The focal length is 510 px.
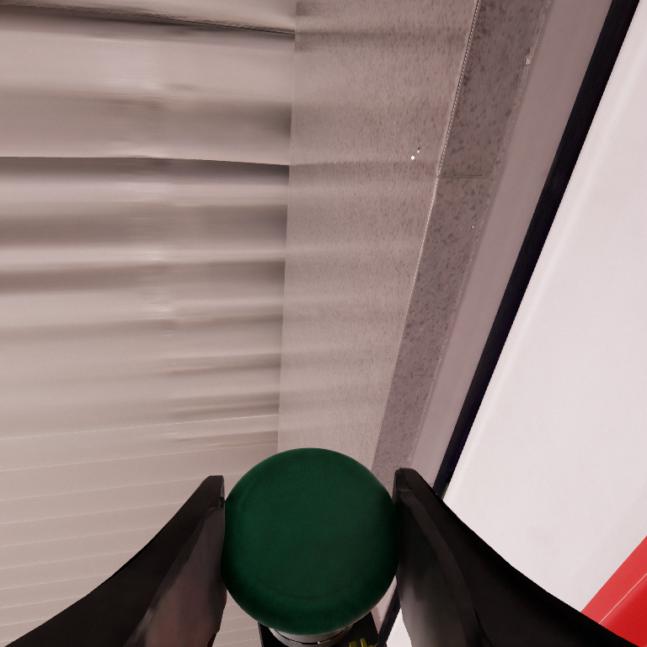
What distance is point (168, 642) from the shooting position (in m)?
0.070

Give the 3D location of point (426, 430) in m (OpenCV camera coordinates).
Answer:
(0.102, 0.105, 0.505)

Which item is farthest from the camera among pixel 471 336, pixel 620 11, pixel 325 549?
pixel 471 336

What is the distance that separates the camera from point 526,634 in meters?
0.064

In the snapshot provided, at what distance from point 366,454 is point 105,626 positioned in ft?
1.514

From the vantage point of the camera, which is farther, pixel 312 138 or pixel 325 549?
pixel 312 138

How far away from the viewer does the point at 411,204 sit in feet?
1.174

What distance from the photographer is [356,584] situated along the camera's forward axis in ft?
0.309

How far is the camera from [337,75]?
0.547 m

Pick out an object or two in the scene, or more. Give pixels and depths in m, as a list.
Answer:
- green button [280,557]: 0.097 m

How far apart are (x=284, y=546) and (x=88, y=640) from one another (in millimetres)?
45

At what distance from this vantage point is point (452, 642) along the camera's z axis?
0.072 metres

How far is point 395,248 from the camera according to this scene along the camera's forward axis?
0.395 m

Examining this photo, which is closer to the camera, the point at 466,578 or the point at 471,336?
the point at 466,578

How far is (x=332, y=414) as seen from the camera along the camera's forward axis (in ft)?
2.187

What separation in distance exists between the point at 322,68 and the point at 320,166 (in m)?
0.113

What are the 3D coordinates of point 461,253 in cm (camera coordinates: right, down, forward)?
(9.5, -4.8, 35.3)

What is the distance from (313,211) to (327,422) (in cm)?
29.5
